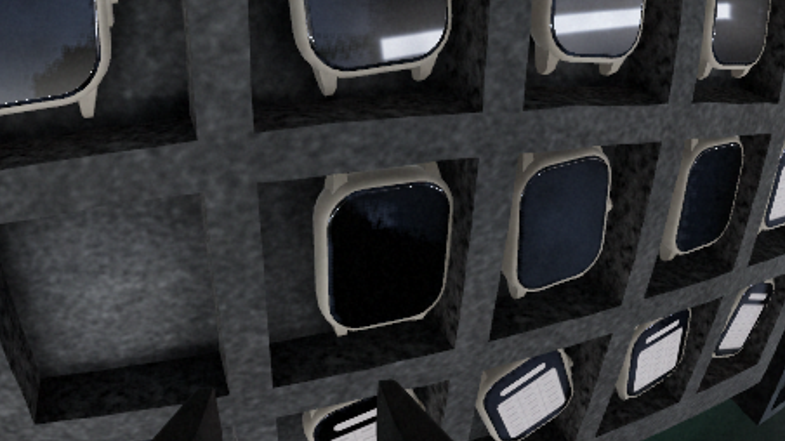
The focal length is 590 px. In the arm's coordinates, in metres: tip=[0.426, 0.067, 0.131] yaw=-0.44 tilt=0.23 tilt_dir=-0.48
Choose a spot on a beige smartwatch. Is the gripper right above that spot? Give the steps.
Beige smartwatch: at (376, 278)
Where the gripper would land: (253, 286)
Offset right in the picture ≈ 0.034 m
Offset up in the picture ≈ -0.009 m
Picture right, in the arm's axes = (cos(yaw), sin(yaw)) = (cos(-0.44), sin(-0.44)) = (0.905, -0.426)
Picture up, in the arm's axes = (-sin(yaw), cos(yaw)) = (0.426, 0.905)
Move = offset right × picture right + offset up × picture up = 0.034 × (0.905, -0.426) + (-0.009) × (0.426, 0.905) = (0.027, -0.023) m
New position = tip + move = (0.426, 0.067) + (0.027, -0.023) = (0.453, 0.044) m
Length of the move = √(0.027² + (-0.023)²) = 0.035 m
Lined up (within 0.02 m)? 0.035 ≥ 0.02, so no
